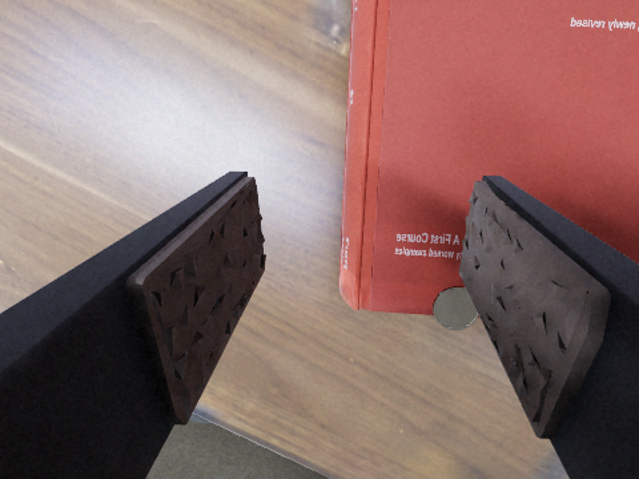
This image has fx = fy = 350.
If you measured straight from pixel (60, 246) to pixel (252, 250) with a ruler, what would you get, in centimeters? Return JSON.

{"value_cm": 21.9}

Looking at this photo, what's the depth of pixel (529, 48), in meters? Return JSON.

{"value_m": 0.146}

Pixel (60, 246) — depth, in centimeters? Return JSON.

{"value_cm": 23.9}

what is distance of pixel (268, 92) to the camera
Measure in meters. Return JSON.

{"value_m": 0.201}

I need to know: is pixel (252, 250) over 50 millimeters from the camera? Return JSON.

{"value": true}

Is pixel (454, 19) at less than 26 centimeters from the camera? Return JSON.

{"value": true}

